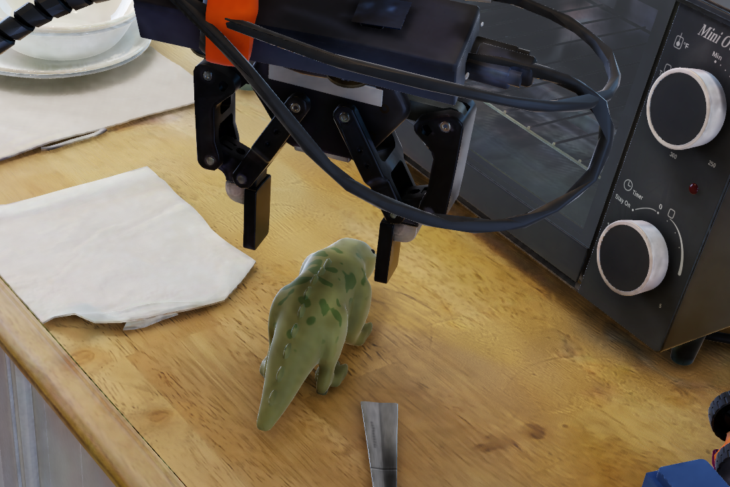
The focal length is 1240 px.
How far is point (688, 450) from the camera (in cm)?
66.5
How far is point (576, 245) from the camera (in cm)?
73.7
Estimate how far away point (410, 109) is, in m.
0.60
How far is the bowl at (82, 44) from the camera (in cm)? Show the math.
Real span ≈ 8.6 cm
Edge pixels: (17, 51), (124, 34)
Span in pixels = √((124 - 17)² + (51 - 34)²) = 108 px
Depth = focal length × real span / span in pixels = 1240 × 8.6 / 108 = 98.7 cm
